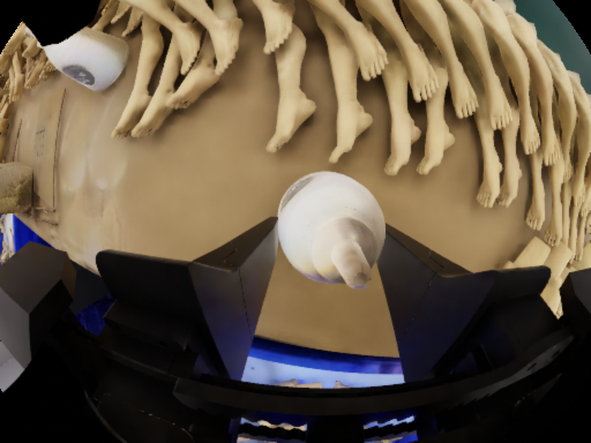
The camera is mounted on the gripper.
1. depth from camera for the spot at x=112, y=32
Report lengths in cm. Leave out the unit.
13.0
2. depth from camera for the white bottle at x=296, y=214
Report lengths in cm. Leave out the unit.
7.3
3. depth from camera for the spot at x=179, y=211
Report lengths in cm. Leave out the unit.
15.7
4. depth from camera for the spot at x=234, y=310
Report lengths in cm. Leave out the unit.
6.1
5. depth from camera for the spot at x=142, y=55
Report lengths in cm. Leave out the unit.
12.1
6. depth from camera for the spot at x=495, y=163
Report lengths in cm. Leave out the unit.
11.9
